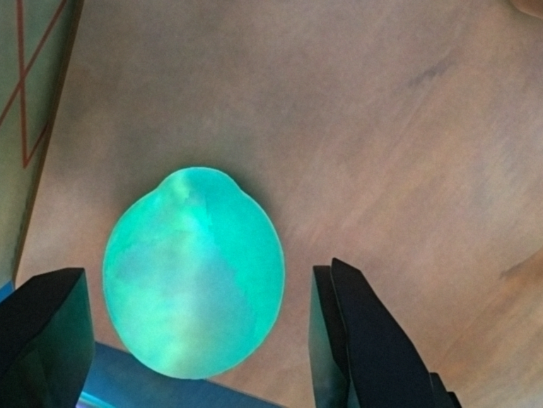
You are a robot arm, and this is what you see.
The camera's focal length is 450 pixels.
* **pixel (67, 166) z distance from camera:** 13.6 centimetres.
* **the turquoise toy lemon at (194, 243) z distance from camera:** 9.9 centimetres.
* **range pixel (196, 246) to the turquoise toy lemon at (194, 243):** 0.1 centimetres.
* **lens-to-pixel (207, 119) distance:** 12.8 centimetres.
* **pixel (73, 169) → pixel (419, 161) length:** 10.3 centimetres.
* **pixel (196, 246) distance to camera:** 9.9 centimetres.
